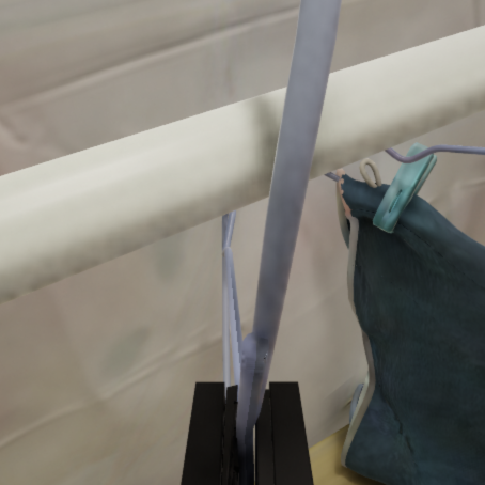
fingertip-to-teal clothespin distance: 23.7 cm.
